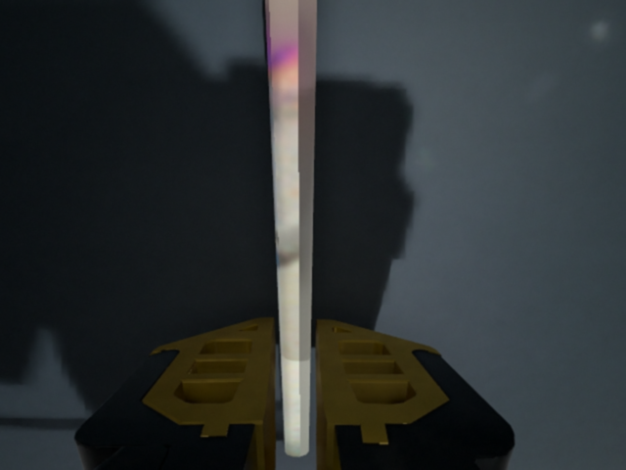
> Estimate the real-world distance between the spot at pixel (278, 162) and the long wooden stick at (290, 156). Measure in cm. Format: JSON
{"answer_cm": 0.3}
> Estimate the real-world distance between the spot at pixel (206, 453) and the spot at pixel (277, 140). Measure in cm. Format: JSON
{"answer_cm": 5.6}
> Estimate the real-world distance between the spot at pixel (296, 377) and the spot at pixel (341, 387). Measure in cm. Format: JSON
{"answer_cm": 5.9}
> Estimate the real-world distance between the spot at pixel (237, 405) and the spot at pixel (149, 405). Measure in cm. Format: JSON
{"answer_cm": 1.4}
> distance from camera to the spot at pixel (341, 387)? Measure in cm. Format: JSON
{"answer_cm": 8.3}
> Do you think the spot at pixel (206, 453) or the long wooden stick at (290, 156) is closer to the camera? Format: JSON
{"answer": "spot at pixel (206, 453)"}
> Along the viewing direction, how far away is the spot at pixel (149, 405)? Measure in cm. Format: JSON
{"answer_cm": 7.5}
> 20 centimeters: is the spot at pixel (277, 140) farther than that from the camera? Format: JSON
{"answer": false}
